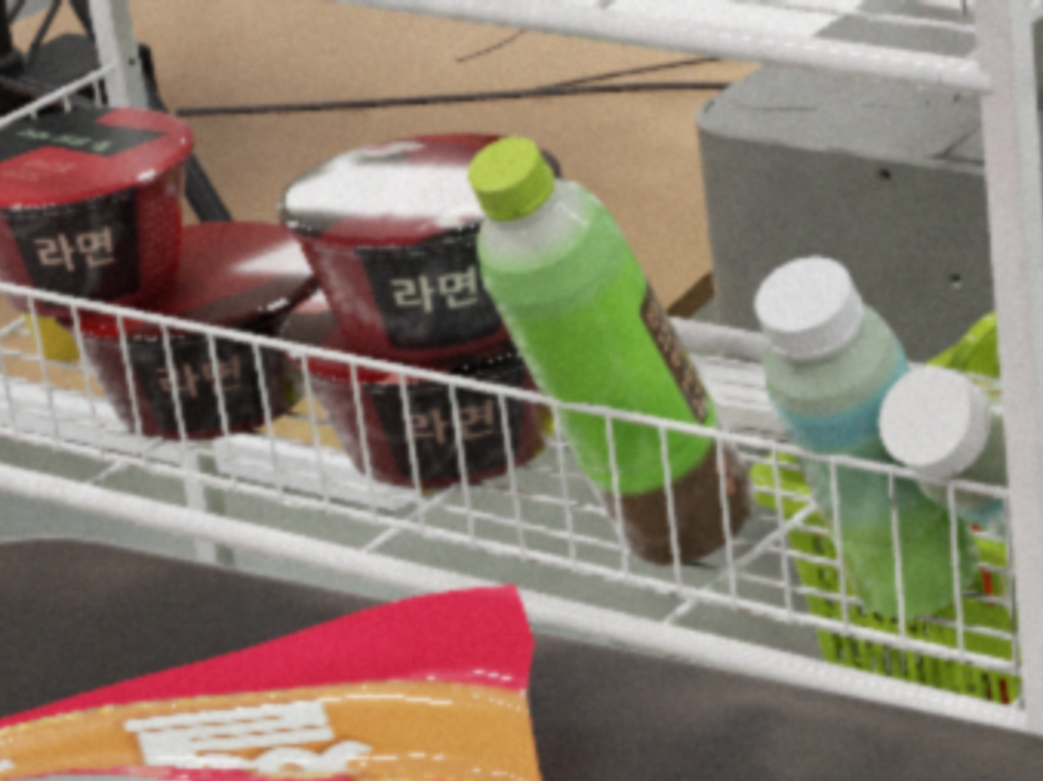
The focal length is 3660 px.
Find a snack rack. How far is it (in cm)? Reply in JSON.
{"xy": [1026, 456], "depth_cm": 134.5}
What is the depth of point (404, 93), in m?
3.119
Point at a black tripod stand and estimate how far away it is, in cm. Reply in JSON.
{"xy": [4, 87], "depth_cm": 297.0}
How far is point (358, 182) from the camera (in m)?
1.609
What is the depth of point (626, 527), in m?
1.536
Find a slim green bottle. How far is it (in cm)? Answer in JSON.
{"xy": [604, 299], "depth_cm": 143.8}
